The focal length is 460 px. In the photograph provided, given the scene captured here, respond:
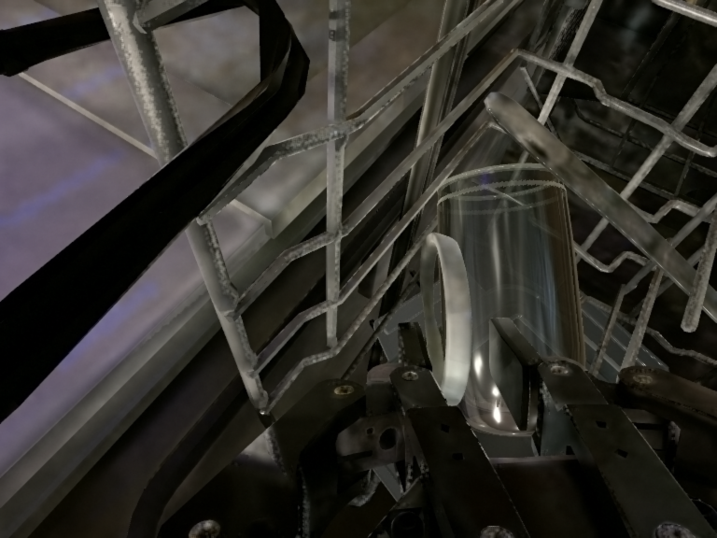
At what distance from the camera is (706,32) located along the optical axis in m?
0.530

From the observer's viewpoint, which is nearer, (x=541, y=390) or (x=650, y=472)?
(x=650, y=472)

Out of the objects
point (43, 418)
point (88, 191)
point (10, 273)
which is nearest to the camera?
point (43, 418)

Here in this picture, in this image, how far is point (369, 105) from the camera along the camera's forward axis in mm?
116

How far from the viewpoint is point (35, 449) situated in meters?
0.178

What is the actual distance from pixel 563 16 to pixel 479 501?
39.2 cm

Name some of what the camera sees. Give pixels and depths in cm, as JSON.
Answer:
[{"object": "ring", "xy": [461, 317], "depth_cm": 18.8}, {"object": "dish", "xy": [572, 168], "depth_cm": 18.4}]

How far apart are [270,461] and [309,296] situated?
0.157 metres

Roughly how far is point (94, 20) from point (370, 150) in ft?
0.725

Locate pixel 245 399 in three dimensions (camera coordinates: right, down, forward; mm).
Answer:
(-54, 62, 219)

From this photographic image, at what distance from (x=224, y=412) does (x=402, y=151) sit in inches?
7.88

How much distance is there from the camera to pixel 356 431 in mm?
116

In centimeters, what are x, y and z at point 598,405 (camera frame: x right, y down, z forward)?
(5.1, 2.9, 9.8)

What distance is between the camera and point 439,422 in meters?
0.095

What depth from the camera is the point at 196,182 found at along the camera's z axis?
0.060 metres

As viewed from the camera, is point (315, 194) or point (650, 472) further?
point (315, 194)

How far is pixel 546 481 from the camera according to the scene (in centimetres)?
8.7

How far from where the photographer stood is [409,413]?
0.098m
